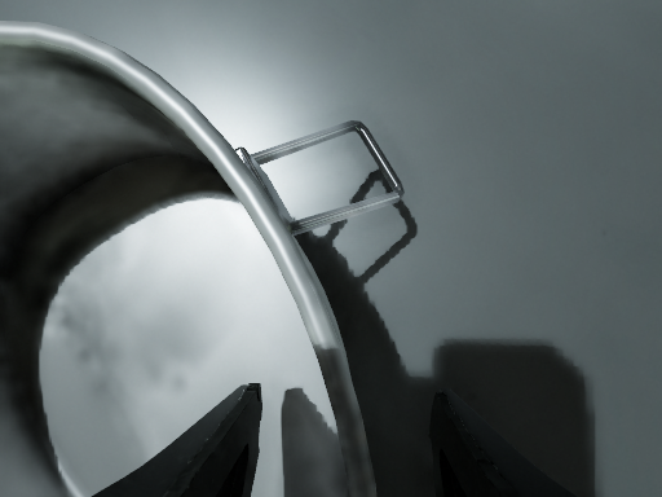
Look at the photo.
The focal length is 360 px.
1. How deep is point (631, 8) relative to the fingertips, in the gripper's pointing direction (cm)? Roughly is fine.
Around 9 centimetres.
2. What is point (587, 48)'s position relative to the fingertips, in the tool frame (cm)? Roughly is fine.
Right 8 centimetres / up 9 centimetres / forward 8 centimetres.
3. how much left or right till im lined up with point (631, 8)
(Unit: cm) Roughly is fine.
Right 10 centimetres.
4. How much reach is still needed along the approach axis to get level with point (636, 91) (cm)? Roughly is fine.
Around 7 centimetres.
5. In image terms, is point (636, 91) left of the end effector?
No.
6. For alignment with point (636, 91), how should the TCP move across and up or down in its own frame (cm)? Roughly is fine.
Right 10 centimetres / up 8 centimetres.
